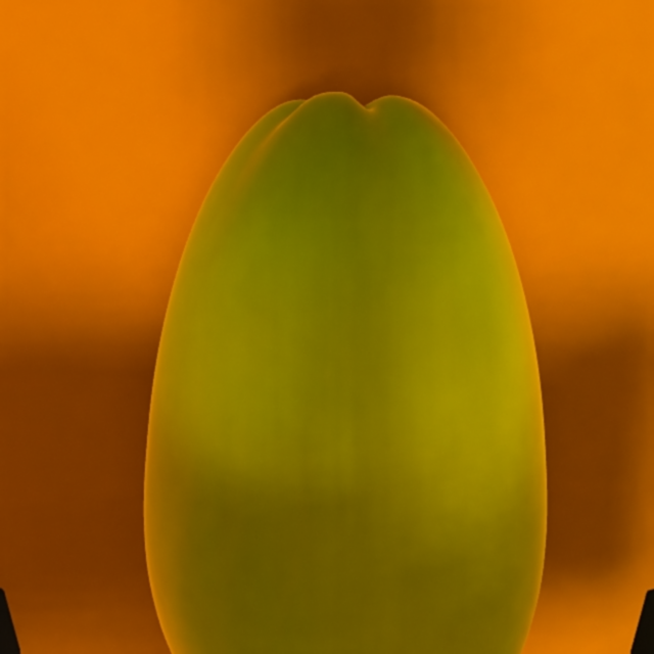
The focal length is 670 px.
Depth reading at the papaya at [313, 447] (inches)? 3.0 inches
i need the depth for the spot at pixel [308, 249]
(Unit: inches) 3.1 inches
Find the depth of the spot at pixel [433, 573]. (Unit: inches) 3.2 inches
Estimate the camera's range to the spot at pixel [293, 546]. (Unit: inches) 3.1 inches
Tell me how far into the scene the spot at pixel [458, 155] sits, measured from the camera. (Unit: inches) 3.5 inches
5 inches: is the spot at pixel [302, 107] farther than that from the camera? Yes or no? no
